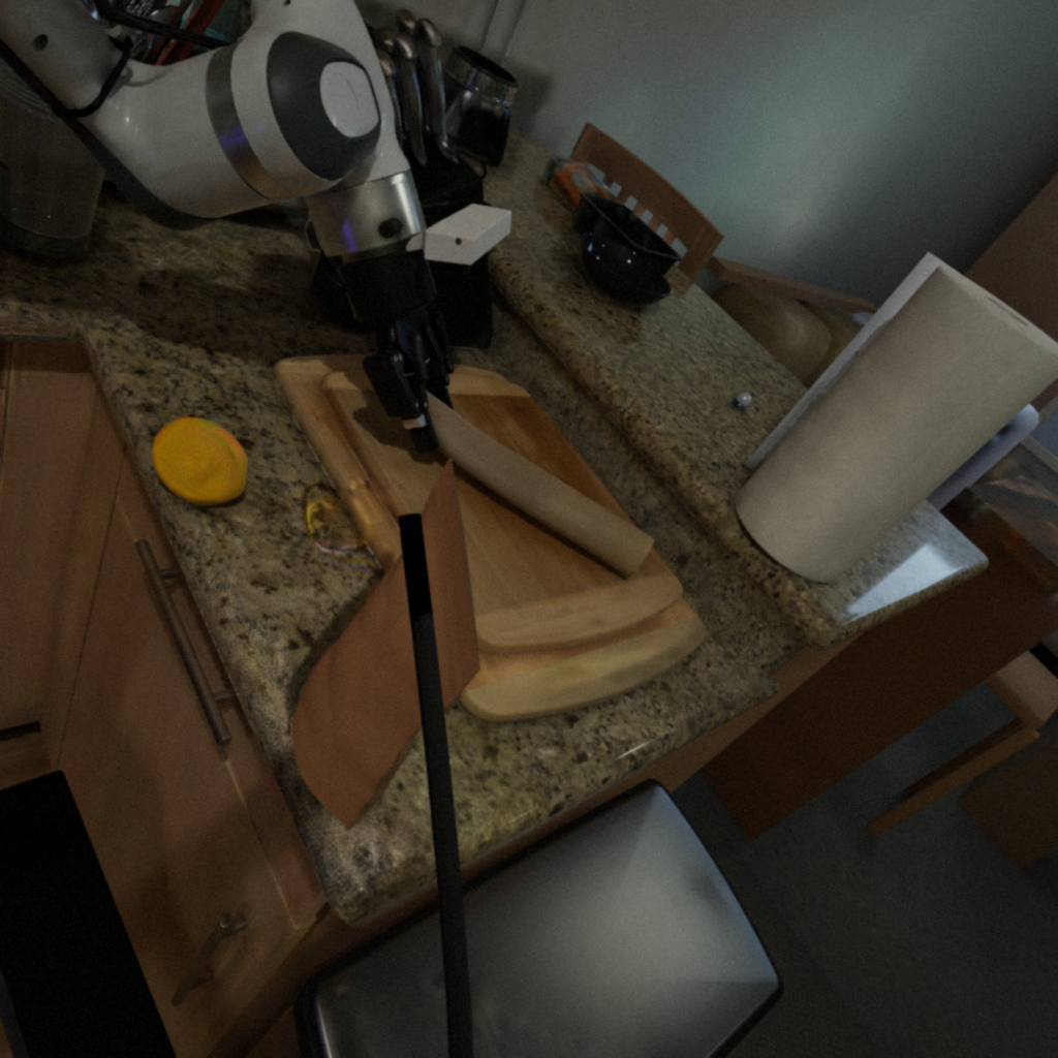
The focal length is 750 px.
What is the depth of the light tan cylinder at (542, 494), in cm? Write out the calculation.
Actual size: about 23.3 cm
Endpoints: (433, 423), (643, 560)
Size in the image = sqrt((643 - 433)^2 + (560 - 423)^2) = 251 px
Distance from the camera = focal length * actual size / size in the image = 750 * 23.3 / 251 = 69.6 cm
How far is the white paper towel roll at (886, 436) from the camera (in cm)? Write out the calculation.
Actual size: about 28.5 cm
Endpoints: (778, 562), (1003, 302)
Size in the image = sqrt((1003 - 778)^2 + (562 - 302)^2) = 344 px
Distance from the camera = focal length * actual size / size in the image = 750 * 28.5 / 344 = 62.1 cm
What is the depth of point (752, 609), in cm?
79.5
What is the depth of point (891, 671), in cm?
153.0
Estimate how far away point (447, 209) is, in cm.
80.9
